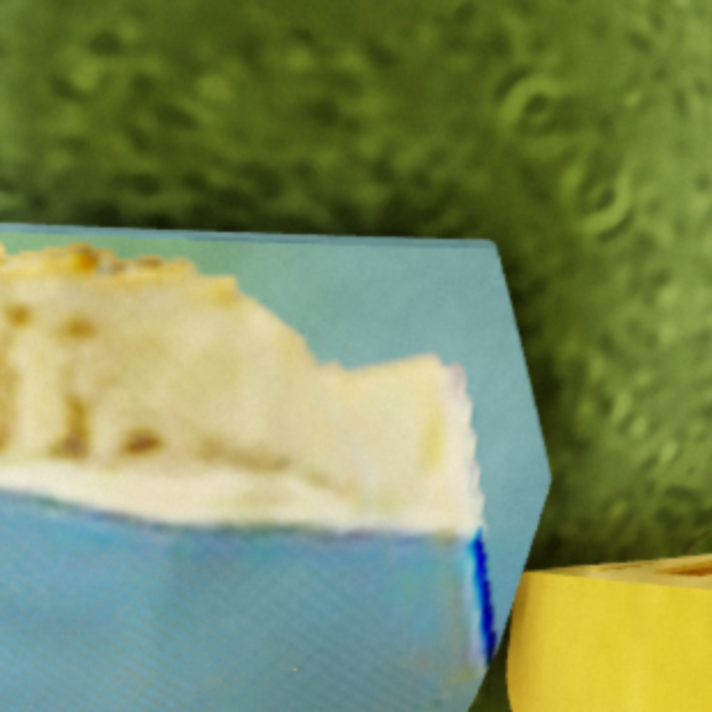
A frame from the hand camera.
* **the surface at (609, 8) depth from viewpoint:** 2.7 inches.
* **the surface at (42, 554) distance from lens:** 3.0 inches.
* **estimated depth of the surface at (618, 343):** 3.2 inches.
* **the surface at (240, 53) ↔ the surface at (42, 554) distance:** 1.8 inches.
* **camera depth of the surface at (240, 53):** 2.6 inches.
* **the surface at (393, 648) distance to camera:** 3.3 inches.
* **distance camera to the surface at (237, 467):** 2.9 inches.
